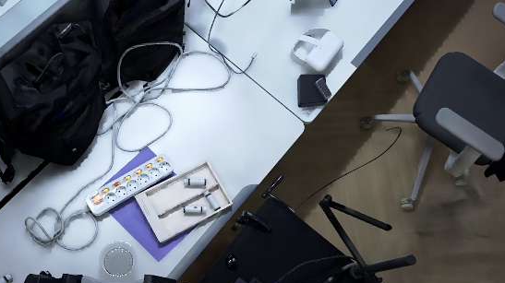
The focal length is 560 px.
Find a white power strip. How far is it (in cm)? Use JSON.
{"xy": [157, 167], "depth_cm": 192.4}
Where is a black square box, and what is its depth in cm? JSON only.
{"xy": [305, 95], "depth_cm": 212.7}
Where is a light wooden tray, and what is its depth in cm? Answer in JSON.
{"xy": [171, 218], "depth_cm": 191.9}
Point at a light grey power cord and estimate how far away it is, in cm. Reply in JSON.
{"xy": [35, 221], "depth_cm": 174.1}
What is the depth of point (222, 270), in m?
1.861
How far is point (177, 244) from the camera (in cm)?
190.1
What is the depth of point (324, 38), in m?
2.178
